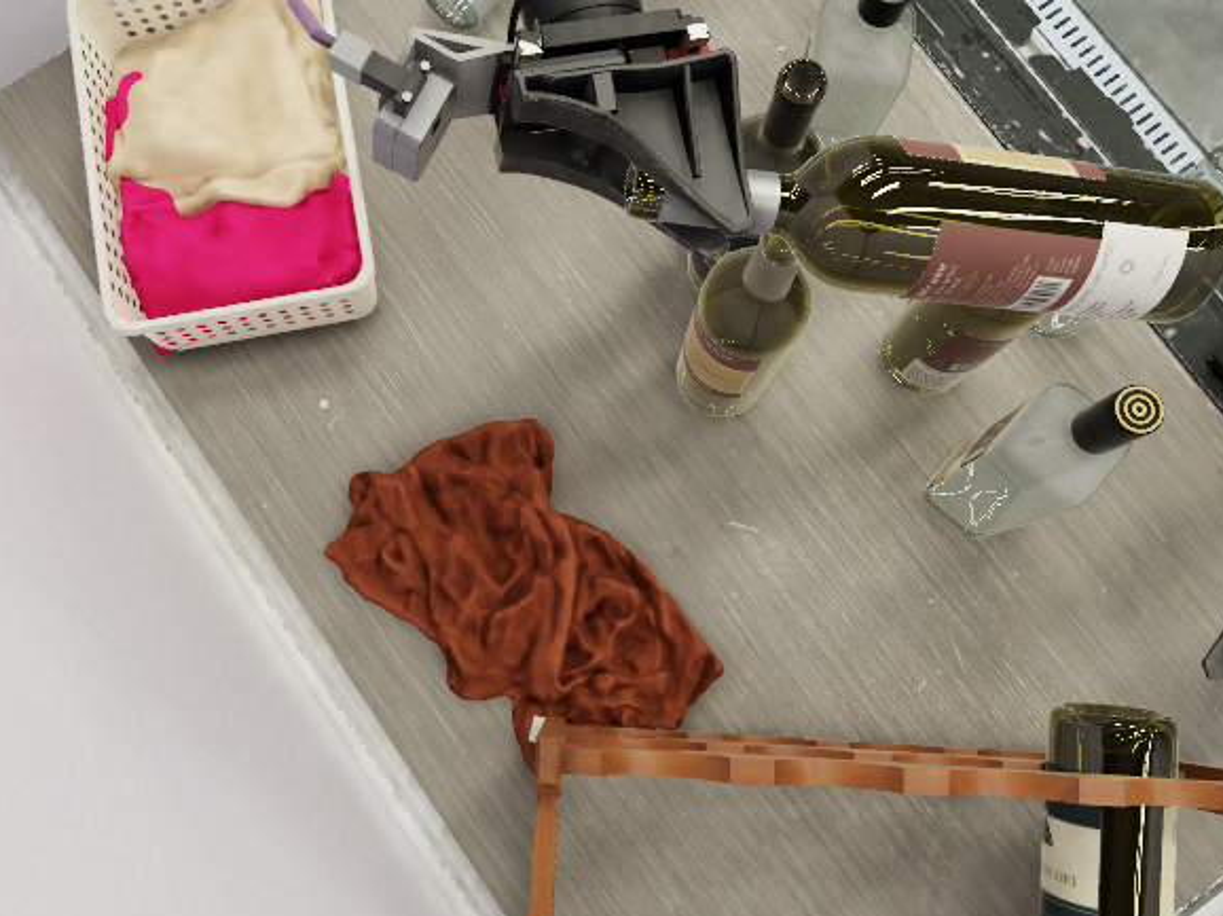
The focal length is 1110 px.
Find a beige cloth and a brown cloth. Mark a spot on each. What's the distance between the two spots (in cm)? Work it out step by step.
Beige cloth: at (246, 108), depth ≈ 90.6 cm
Brown cloth: at (540, 589), depth ≈ 85.3 cm
Gap across the image ≈ 45.7 cm
Depth gap = 90.6 - 85.3 = 5.3 cm
Straight-line distance = sqrt(gap across the image^2 + depth gap^2) = sqrt(45.7^2 + 5.3^2) = 46.0 cm
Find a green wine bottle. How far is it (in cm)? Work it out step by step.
Location: (1166, 263)
Edges: (978, 306), (997, 150)
Span in the image = sqrt((997 - 978)^2 + (306 - 150)^2) = 157 px
Physical span ≈ 7.3 cm
Distance = focal length * physical span / span in the image = 1110 * 7.3 / 157 = 51.6 cm
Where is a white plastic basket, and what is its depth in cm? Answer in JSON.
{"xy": [130, 320], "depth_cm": 87.5}
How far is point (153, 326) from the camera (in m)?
0.84
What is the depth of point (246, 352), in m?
0.93
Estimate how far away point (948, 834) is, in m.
0.86
